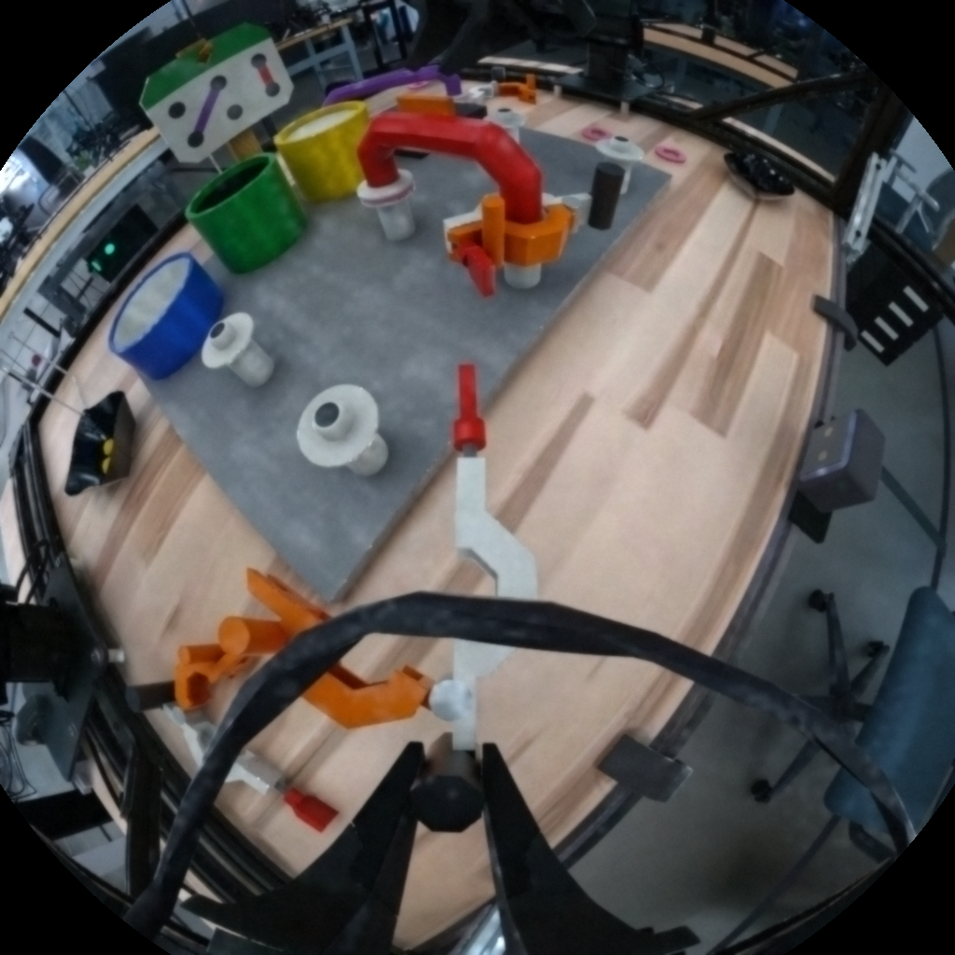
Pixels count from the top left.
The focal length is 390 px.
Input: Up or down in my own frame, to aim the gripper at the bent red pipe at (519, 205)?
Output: up
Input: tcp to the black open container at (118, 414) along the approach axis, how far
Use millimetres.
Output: about 156 mm
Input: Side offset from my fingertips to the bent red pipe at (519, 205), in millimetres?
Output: right 29 mm
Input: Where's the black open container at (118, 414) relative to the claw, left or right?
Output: left
